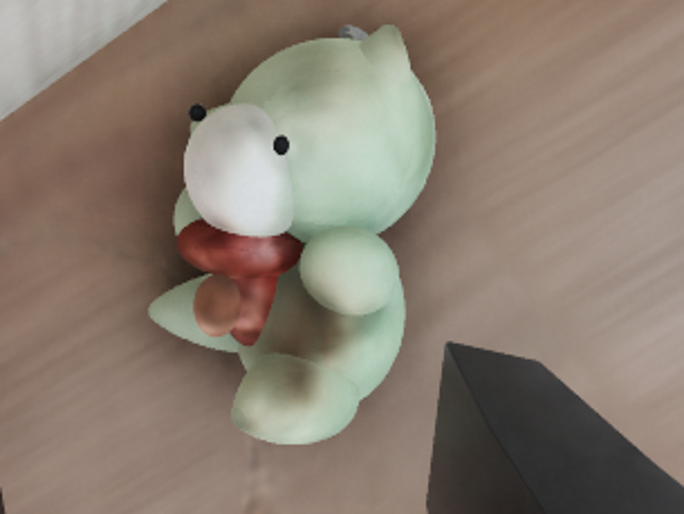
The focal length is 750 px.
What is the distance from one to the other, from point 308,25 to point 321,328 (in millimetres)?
61

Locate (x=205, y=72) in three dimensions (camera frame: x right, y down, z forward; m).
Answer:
(-0.027, -0.036, 0.145)

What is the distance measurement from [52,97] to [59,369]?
0.056 m

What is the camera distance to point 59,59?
13.0 cm

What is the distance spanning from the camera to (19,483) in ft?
0.508

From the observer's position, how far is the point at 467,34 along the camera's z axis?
0.150m

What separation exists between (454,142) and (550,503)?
0.103 m

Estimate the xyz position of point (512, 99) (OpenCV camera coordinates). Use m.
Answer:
(0.033, -0.031, 0.153)

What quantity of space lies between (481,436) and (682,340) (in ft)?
0.361

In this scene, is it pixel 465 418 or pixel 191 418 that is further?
pixel 191 418

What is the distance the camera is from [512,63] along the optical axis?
15.2 centimetres

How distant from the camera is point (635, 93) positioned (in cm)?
15.5

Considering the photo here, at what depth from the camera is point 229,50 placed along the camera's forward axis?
0.476 ft

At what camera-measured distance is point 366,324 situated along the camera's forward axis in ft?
0.417

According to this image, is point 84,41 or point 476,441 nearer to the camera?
point 476,441

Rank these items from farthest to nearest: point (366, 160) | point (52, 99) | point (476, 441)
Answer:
point (52, 99) > point (366, 160) > point (476, 441)

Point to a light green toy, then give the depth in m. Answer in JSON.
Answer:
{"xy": [256, 158], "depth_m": 0.116}

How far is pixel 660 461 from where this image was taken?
0.169 metres
